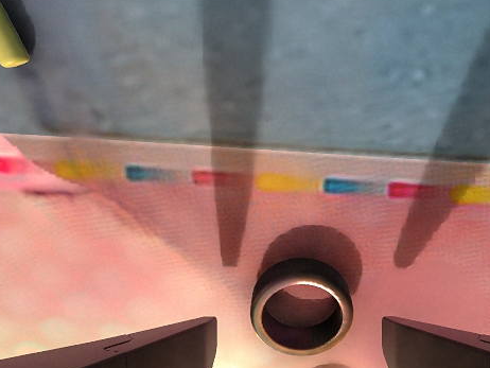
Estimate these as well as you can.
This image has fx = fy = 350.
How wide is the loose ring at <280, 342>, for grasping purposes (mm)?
Just about 32 mm.
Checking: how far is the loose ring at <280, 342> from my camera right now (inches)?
Roughly 4.4 in from the viewpoint.
